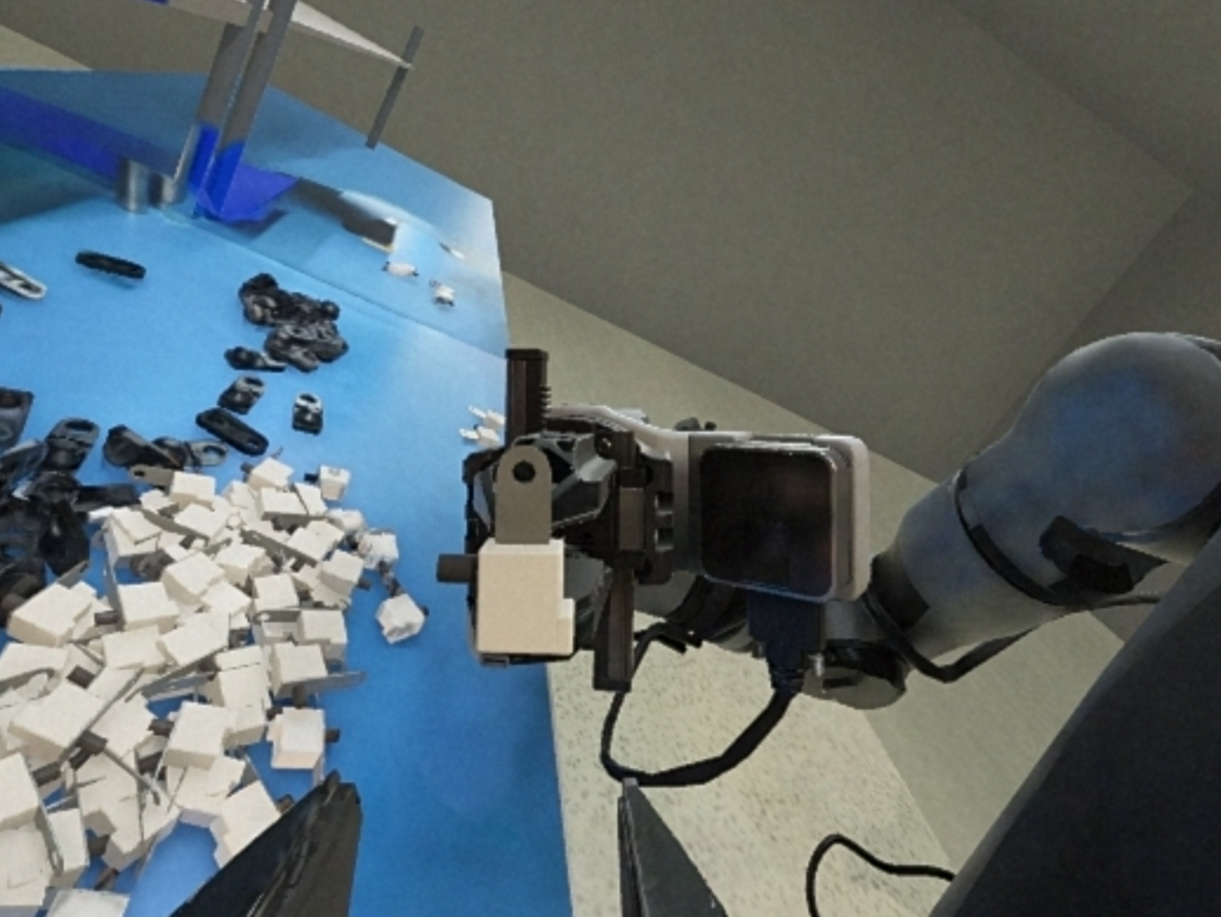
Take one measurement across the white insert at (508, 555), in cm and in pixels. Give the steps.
Real size ≈ 2.2 cm
Edges: (436, 567), (563, 547)
Apparent size = sqrt((563 - 436)^2 + (567 - 547)^2) = 129 px
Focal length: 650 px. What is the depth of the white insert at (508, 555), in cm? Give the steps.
Distance from the camera = focal length * real size / apparent size = 650 * 2.2 / 129 = 11.1 cm
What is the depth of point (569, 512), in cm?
13.0
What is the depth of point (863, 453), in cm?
19.1
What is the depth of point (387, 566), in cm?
35.6
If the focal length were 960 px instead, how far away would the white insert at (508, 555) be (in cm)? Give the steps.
Distance from the camera = focal length * real size / apparent size = 960 * 2.2 / 129 = 16.4 cm
